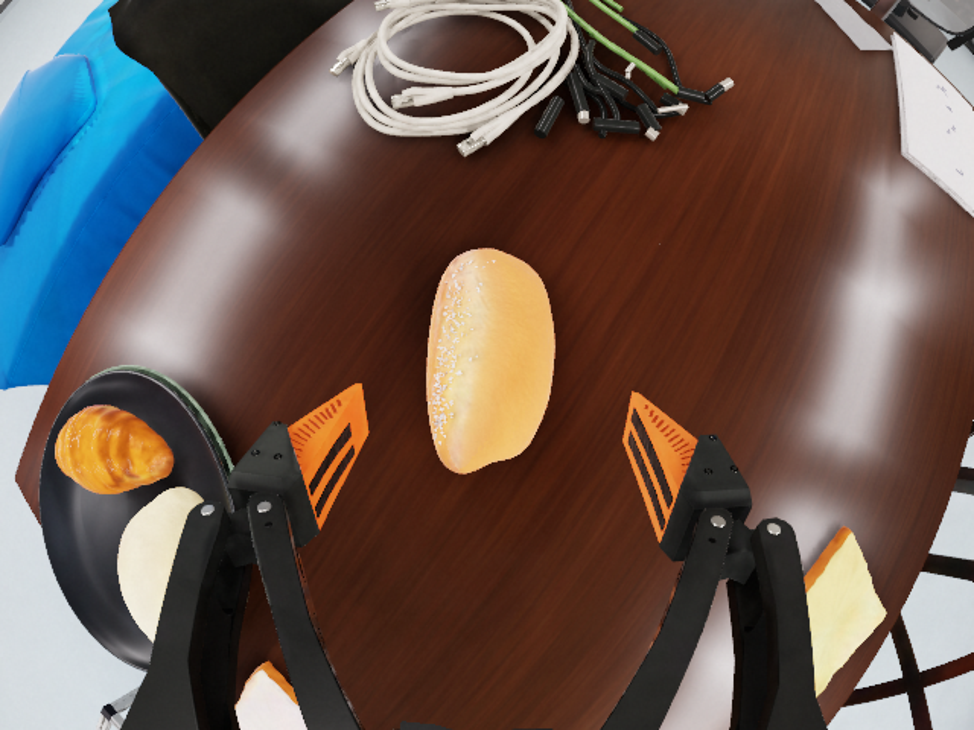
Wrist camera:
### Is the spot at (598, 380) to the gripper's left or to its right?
Right

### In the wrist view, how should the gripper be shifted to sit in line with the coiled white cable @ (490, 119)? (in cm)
1.0 centimetres to the left / 13.1 centimetres up

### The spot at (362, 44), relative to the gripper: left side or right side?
Left

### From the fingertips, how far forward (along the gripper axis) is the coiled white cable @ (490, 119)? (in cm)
21.1 centimetres

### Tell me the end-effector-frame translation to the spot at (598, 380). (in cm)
6.7 centimetres to the right / 3.9 centimetres down / 9.3 centimetres forward

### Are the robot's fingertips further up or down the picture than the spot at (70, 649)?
Up

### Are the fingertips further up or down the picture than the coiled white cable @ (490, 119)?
Down

